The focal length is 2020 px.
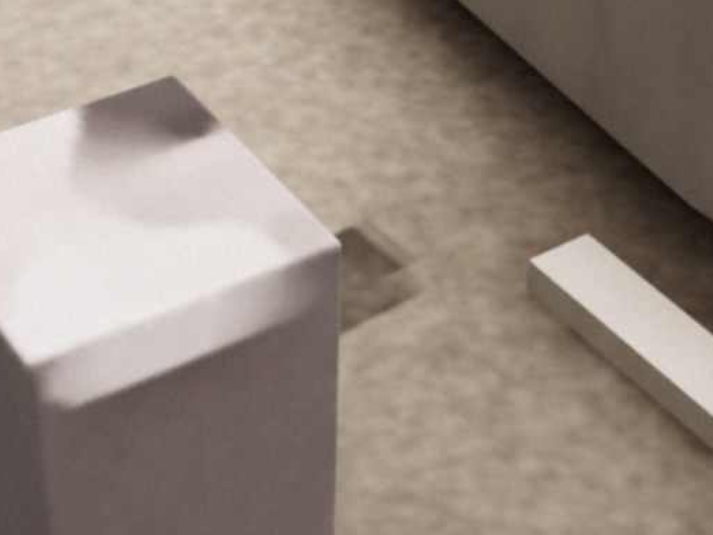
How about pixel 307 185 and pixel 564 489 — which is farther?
pixel 307 185

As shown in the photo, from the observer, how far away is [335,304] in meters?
1.000

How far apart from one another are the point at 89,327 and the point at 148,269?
0.158 ft

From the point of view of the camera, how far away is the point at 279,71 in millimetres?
1900

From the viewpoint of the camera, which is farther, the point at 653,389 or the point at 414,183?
the point at 414,183

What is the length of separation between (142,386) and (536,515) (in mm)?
579

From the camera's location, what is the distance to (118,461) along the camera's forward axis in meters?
0.976

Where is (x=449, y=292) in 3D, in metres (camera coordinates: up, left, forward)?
(-0.020, -0.076, 1.661)

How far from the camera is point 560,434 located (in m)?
1.537

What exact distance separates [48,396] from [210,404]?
0.316 ft

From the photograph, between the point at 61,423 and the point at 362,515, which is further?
the point at 362,515

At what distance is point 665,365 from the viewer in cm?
155.4

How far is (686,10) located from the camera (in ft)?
5.292

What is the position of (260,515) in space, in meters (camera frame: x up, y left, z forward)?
(-0.131, 0.050, 1.063)

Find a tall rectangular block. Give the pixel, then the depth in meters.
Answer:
[45,345], 0.916 meters

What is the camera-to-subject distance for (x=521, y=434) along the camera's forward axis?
1.536 metres

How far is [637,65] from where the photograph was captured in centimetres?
169.7

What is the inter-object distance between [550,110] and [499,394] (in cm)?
38.5
